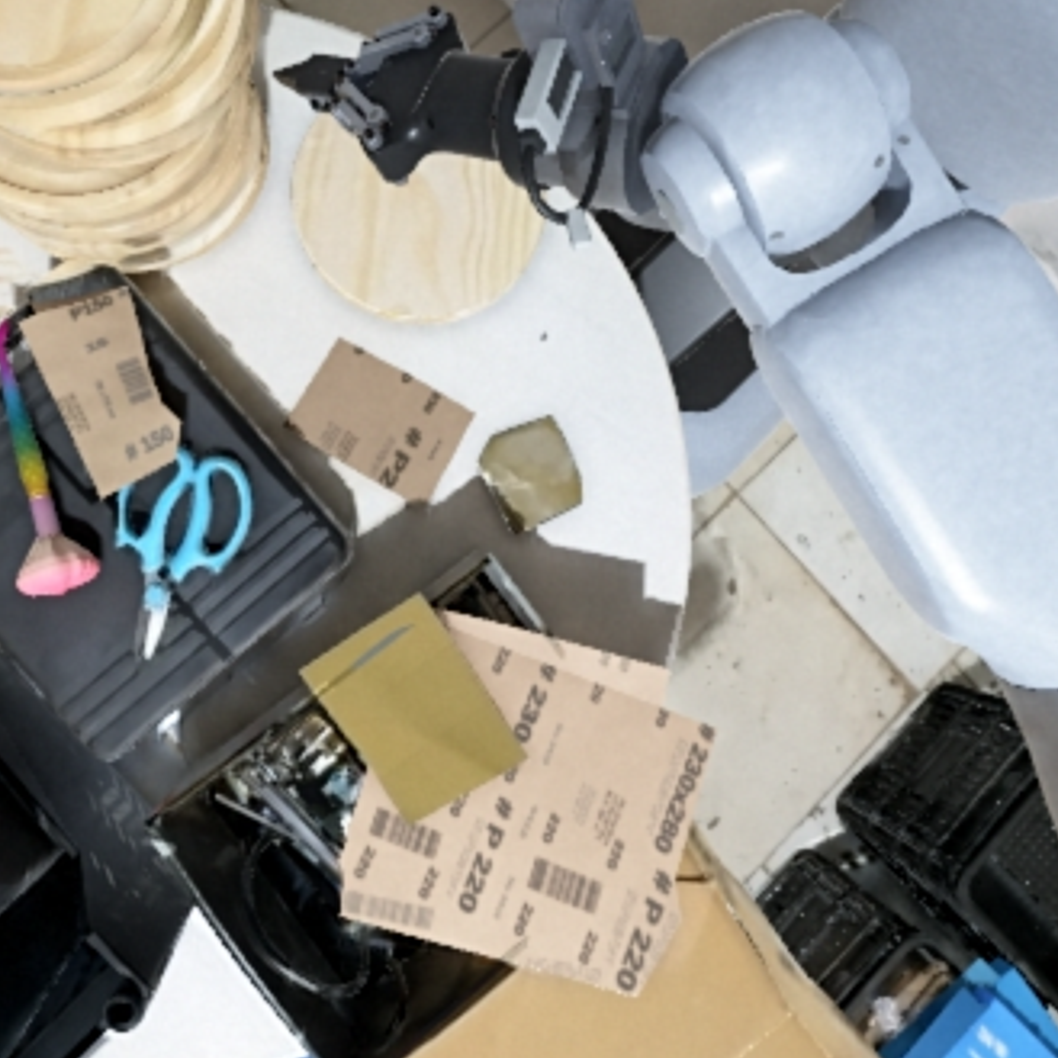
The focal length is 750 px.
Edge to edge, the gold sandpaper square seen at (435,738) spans 0.09 m.
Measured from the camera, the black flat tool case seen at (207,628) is 0.52 m away.
